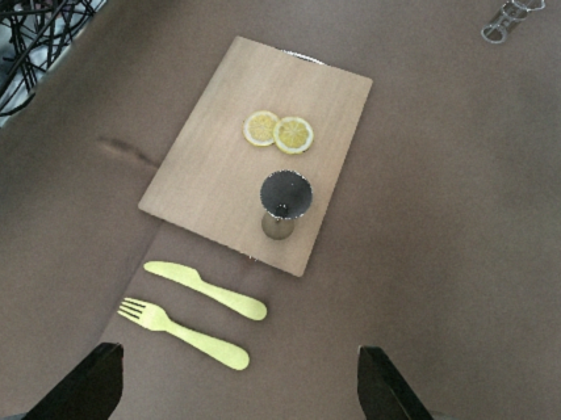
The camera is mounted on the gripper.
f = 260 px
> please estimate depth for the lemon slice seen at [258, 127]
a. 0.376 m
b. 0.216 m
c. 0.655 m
a. 0.376 m
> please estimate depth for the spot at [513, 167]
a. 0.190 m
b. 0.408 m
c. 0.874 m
b. 0.408 m
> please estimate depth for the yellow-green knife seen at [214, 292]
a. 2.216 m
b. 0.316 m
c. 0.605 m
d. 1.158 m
b. 0.316 m
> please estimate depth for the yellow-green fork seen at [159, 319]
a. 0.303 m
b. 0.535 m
a. 0.303 m
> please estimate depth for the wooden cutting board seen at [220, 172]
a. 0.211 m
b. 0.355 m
b. 0.355 m
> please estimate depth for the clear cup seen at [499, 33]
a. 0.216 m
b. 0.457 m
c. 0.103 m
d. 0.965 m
b. 0.457 m
